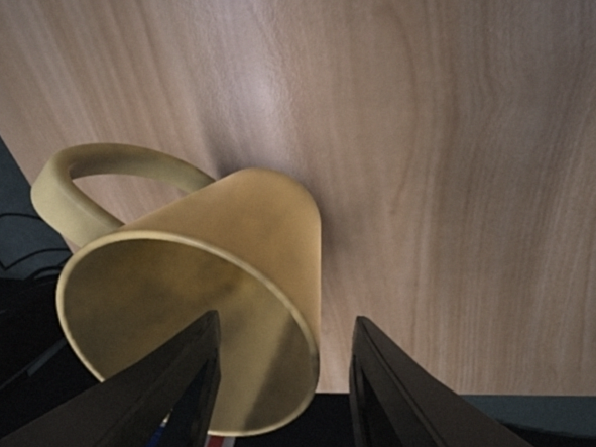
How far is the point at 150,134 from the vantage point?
16.7 cm

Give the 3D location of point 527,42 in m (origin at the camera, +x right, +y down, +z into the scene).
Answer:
(0.097, -0.076, 0.125)

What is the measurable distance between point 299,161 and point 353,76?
0.049 m

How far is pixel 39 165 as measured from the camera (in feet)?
0.616

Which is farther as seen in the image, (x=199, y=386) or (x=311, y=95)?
(x=311, y=95)

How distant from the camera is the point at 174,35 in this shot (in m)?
0.144

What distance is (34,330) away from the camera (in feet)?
3.127

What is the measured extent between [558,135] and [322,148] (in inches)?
4.33

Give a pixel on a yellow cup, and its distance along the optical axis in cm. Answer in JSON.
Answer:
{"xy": [206, 237], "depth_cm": 7.4}

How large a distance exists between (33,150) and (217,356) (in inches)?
7.67

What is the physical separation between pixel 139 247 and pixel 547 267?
0.212 metres

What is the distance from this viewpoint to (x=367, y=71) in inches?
5.42

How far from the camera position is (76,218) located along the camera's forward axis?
0.085m

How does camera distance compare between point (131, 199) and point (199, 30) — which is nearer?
point (199, 30)

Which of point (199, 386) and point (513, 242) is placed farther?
point (513, 242)

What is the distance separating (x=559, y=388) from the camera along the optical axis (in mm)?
199

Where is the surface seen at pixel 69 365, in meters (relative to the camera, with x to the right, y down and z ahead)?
(-0.817, 0.508, 1.001)

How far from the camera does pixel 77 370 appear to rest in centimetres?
102.1
